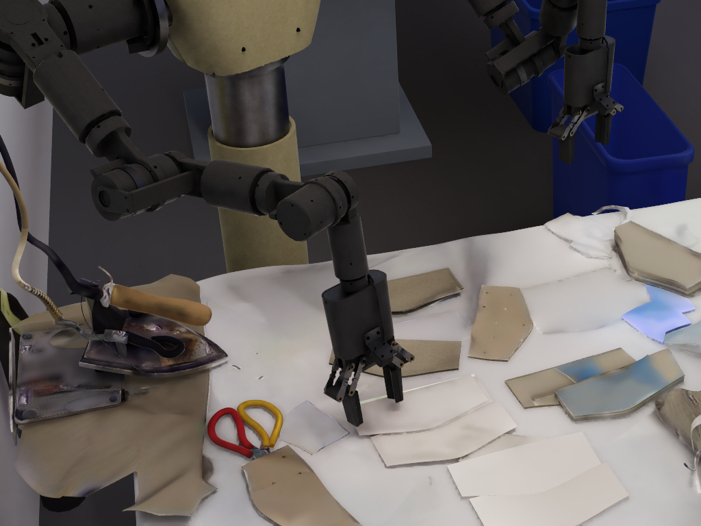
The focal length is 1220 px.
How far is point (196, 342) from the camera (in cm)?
187.6
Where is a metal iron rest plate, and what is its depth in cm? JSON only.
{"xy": [50, 374], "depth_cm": 189.4}
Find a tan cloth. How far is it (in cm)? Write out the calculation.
Pixel: (79, 466)
Endpoints: (17, 454), (203, 442)
Apparent span = sqrt((203 - 17)^2 + (454 - 442)^2) = 186 px
True span ≈ 28.3 cm
Depth = focal length * true span / apparent span = 1220 * 28.3 / 186 = 185.6 cm
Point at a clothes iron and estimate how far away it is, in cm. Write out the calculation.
Pixel: (150, 343)
Endpoints: (128, 374), (157, 296)
Apparent span = sqrt((157 - 128)^2 + (374 - 296)^2) = 83 px
True span ≈ 12.8 cm
Depth = focal length * true span / apparent span = 1220 * 12.8 / 83 = 188.1 cm
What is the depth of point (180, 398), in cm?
183.3
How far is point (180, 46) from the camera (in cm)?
198.7
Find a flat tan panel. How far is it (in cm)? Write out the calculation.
Pixel: (497, 312)
Endpoints: (474, 319), (532, 328)
Apparent span = sqrt((532 - 474)^2 + (328 - 319)^2) = 59 px
True span ≈ 9.3 cm
Depth = focal length * true span / apparent span = 1220 * 9.3 / 59 = 192.3 cm
